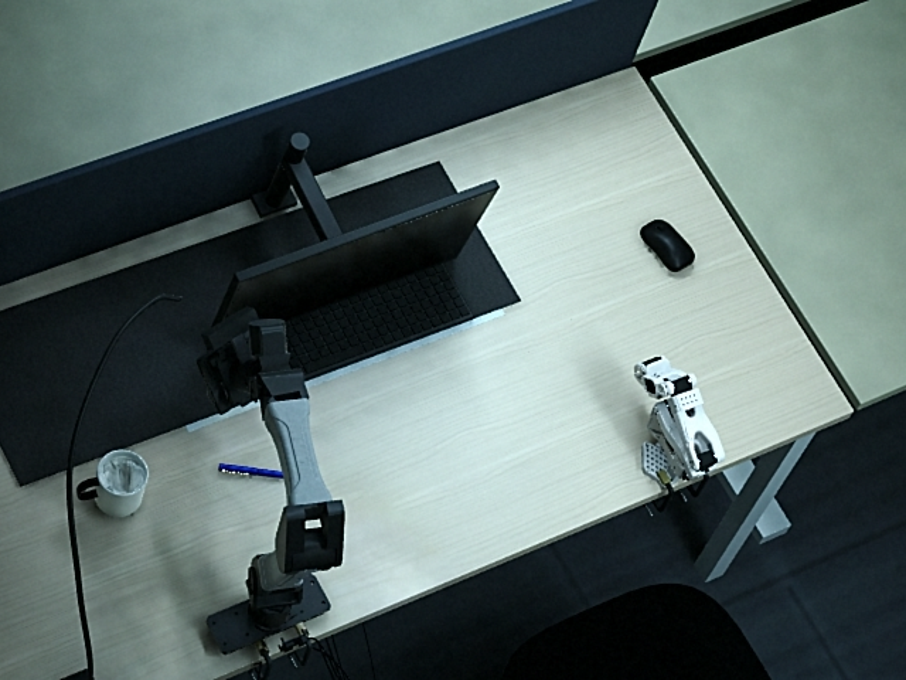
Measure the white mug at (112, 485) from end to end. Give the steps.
True size ≈ 11.0 cm
Edge pixels: (100, 509), (131, 452)
Size in the image = √((131 − 100)² + (509 − 452)²) = 65 px
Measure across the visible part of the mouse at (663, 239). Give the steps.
True size ≈ 10.9 cm
Edge pixels: (649, 222), (686, 266)
Size in the image = √((686 − 649)² + (266 − 222)²) = 57 px
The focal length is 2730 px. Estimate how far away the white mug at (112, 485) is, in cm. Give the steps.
Depth = focal length × true size / size in the image = 2730 × 11.0 / 65 = 462.0 cm
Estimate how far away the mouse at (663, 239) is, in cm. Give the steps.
Depth = focal length × true size / size in the image = 2730 × 10.9 / 57 = 522.1 cm
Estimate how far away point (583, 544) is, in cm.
548.7
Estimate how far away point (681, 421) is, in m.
4.614
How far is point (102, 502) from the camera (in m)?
4.461
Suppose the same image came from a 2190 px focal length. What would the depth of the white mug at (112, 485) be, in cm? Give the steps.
Depth = focal length × true size / size in the image = 2190 × 11.0 / 65 = 370.6 cm
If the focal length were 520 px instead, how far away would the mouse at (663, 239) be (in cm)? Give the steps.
Depth = focal length × true size / size in the image = 520 × 10.9 / 57 = 99.4 cm
